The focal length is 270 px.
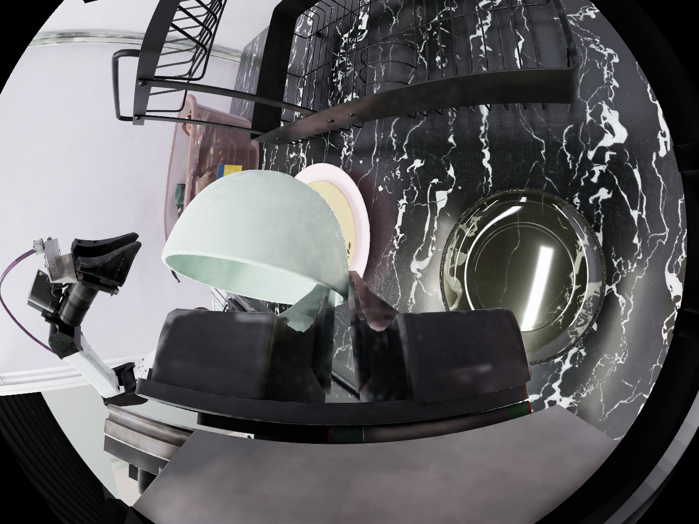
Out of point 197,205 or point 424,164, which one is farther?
point 424,164

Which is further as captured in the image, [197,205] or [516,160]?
[516,160]

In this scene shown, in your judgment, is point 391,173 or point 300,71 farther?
point 300,71

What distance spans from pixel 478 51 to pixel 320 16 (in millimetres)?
347

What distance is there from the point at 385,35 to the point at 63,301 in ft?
2.142

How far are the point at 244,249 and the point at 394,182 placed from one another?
23.7 cm

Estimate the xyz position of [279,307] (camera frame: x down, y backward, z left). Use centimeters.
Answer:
(8.8, -49.8, 13.4)

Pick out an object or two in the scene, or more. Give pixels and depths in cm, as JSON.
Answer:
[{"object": "dark glass plate", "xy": [543, 248], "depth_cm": 18.7}, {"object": "black dish rack", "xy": [513, 84], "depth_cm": 12.8}, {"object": "light green bowl", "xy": [260, 237], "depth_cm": 9.4}]

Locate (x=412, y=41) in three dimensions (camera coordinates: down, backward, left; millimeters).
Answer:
(-272, -244, -78)

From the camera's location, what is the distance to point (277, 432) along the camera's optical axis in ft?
0.143

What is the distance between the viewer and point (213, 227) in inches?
3.64

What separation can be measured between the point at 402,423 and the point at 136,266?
88.7cm

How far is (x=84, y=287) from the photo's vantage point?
27.7 centimetres

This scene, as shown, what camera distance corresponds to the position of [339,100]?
340mm

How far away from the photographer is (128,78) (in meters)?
0.444

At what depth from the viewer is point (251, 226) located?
0.095m

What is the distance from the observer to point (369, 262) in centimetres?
33.1

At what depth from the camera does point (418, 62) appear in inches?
9.68
